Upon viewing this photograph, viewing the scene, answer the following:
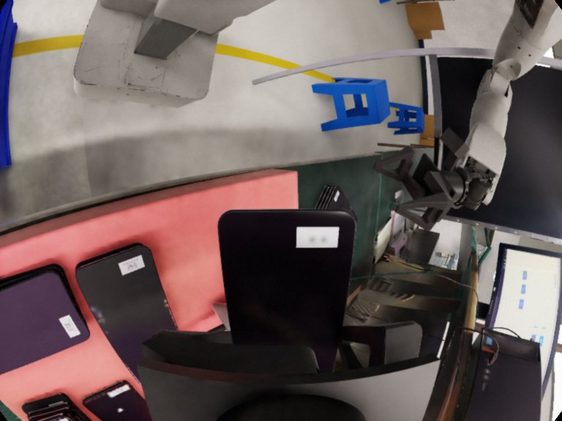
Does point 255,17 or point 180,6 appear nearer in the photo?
point 180,6

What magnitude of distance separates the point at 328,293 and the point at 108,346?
0.241 m

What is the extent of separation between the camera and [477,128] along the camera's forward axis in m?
0.361

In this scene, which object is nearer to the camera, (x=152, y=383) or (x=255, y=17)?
(x=152, y=383)

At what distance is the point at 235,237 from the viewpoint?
127 mm

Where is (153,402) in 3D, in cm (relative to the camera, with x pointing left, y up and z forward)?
(4.4, -6.7, 5.5)

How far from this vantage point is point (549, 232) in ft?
1.544

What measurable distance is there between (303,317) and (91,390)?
28.0 centimetres

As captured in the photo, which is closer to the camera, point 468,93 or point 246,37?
point 468,93

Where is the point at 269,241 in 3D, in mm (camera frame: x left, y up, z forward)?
(6, -17, 128)

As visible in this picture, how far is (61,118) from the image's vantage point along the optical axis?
574mm

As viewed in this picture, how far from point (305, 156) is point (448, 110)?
44.10 inches

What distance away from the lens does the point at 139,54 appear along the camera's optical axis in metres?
0.558

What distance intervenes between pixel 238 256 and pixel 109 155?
0.948 meters

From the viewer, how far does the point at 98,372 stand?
168mm

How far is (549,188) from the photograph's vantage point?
17.35 inches

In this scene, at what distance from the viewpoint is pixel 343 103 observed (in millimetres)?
1536

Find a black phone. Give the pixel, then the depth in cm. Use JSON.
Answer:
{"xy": [121, 306], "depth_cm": 17.1}
